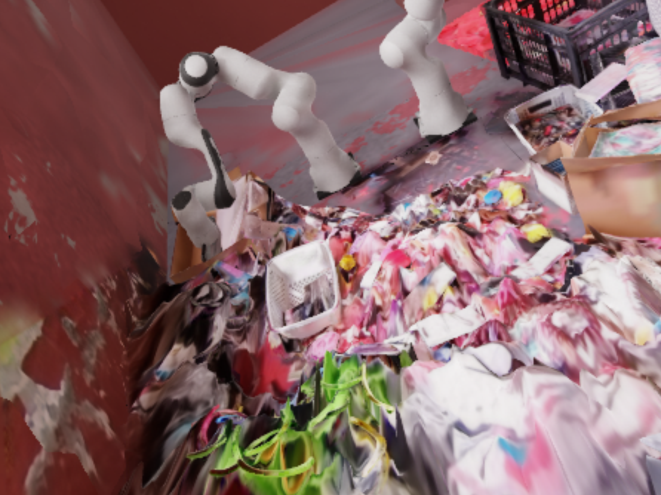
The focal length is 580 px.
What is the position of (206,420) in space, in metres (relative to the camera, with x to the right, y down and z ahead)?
(-0.262, 0.365, 1.189)

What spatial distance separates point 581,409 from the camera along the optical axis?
0.96m

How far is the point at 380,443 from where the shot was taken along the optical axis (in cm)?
95.1

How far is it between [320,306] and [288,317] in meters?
0.10

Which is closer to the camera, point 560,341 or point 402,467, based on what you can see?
point 402,467

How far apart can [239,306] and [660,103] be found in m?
1.06

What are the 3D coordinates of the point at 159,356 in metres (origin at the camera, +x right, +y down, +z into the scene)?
(-0.477, 0.304, 1.564)

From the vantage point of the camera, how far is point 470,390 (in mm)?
1052

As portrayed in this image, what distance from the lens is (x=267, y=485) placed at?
91.8 cm

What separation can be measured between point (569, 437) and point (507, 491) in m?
0.13

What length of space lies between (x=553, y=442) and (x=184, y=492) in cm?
60.1

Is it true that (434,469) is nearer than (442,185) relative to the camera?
Yes

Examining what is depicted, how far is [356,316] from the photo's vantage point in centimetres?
153.0

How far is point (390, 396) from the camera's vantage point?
1088 mm

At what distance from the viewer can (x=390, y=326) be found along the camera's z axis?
1425 millimetres

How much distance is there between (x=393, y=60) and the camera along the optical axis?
5.963 ft

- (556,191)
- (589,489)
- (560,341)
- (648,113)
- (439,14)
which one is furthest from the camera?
(439,14)
